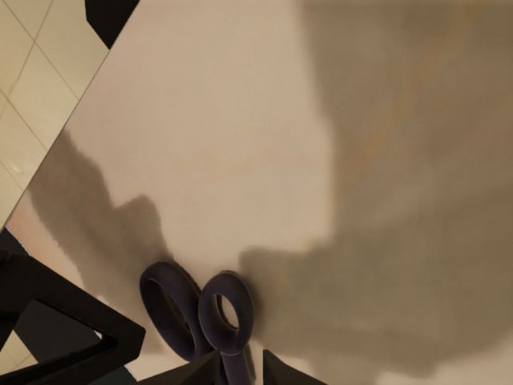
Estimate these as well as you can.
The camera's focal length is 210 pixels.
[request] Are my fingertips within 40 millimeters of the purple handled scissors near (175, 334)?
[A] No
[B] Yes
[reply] A
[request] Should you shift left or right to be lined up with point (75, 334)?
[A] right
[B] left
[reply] B
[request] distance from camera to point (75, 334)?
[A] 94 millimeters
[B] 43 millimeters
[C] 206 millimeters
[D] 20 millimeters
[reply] C
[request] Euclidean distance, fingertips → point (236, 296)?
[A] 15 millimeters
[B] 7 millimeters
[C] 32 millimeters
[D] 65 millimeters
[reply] C
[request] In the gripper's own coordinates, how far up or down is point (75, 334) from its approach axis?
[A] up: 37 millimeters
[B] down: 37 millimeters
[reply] B
